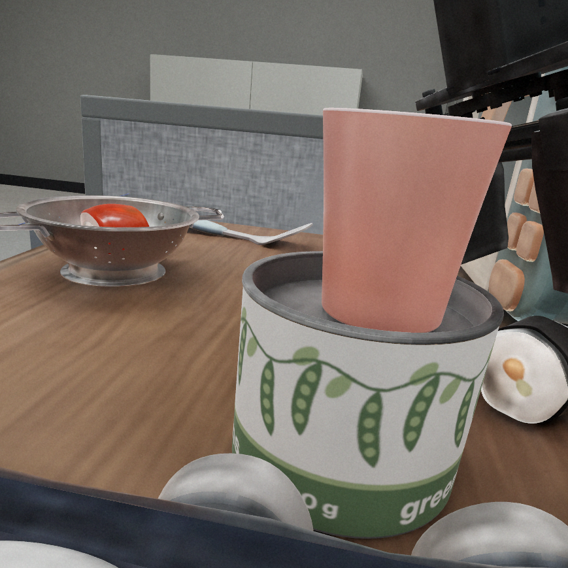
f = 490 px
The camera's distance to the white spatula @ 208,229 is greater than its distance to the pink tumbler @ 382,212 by 28.8 centimetres.
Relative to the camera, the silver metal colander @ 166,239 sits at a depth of 26.1 centimetres.
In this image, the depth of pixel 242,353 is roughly 12.4 centimetres.
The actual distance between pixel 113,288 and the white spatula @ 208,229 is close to 14.5 centimetres.
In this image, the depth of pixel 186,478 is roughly 7.9 centimetres.
